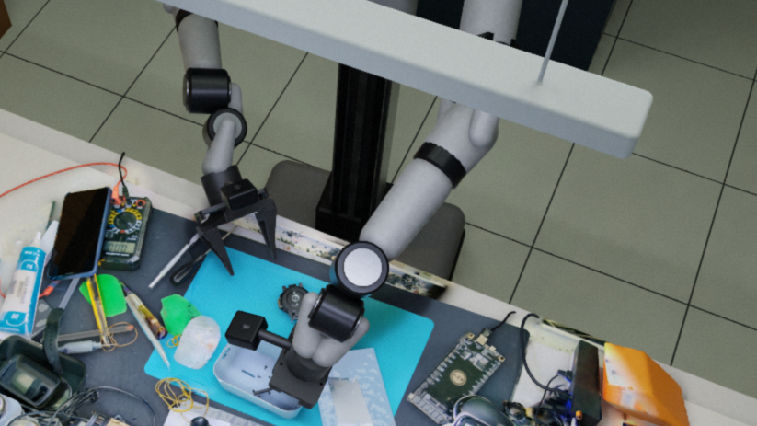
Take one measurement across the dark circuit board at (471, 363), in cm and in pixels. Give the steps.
Real span ≈ 6.8 cm
Endpoints: (451, 347), (488, 378)
Span in pixels = √((488 − 451)² + (378 − 347)²) = 48 px
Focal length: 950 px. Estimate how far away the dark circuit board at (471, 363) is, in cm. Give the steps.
Depth = focal length × real span / span in pixels = 950 × 6.8 / 48 = 134.6 cm
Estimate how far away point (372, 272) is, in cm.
109.6
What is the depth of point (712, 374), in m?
2.184
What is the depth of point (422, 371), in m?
1.333
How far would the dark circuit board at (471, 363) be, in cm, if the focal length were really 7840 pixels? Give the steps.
Depth = focal length × real span / span in pixels = 7840 × 6.8 / 48 = 1110.7 cm
